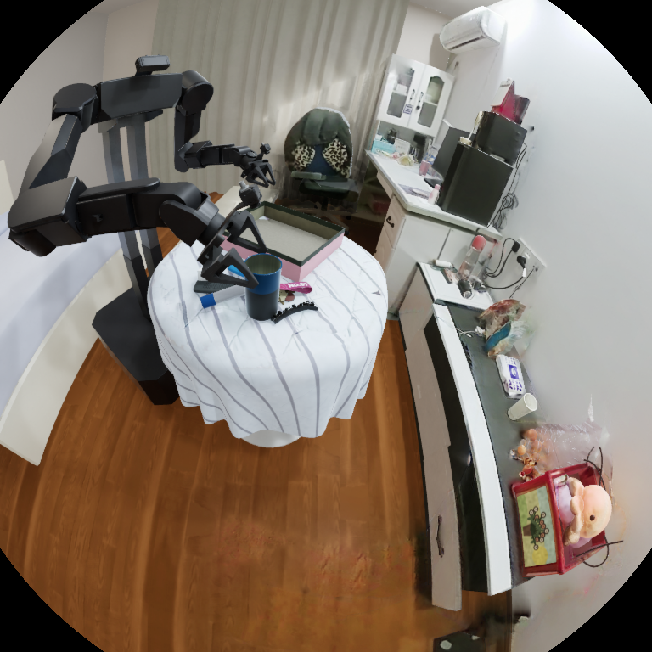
* **camera distance difference the bottle at [476, 246] vs the snack bag at [503, 337]:** 9.0 inches
* **depth of the wet wipes pack at [507, 368]:** 37.1 inches
* **distance from camera to the plush toy at [580, 496]:** 15.3 inches
* **farther from camera (pixel [533, 519] vs pixel [210, 163]):** Pixel [210, 163]
